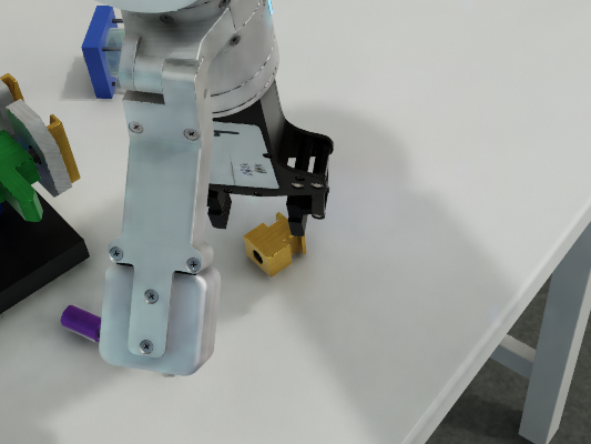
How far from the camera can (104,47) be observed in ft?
2.162

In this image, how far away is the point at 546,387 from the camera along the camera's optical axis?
3.902ft

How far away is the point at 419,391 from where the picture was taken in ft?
1.683

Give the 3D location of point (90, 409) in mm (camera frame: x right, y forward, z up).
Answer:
(-110, 520, -100)

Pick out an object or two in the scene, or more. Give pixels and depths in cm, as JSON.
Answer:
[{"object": "slider", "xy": [271, 245], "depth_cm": 56.2}, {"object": "green block", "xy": [8, 174], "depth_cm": 48.8}, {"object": "pin", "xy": [74, 321], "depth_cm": 54.3}]

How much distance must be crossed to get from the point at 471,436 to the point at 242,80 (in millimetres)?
1012

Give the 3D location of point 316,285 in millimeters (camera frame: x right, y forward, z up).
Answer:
(12, 564, -37)

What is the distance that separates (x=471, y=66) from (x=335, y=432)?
0.303 metres

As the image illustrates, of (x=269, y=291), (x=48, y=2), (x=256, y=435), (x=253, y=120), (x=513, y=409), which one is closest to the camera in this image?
(x=253, y=120)

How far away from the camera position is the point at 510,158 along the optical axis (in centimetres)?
62.1

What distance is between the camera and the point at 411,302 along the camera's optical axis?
1.809 feet

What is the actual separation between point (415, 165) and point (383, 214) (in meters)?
0.047

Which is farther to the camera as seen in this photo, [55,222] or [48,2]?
[48,2]

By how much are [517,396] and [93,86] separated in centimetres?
87.1

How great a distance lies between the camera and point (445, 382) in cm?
51.5

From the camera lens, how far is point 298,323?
0.547 m

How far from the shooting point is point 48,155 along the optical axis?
49.5cm

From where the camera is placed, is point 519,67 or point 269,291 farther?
point 519,67
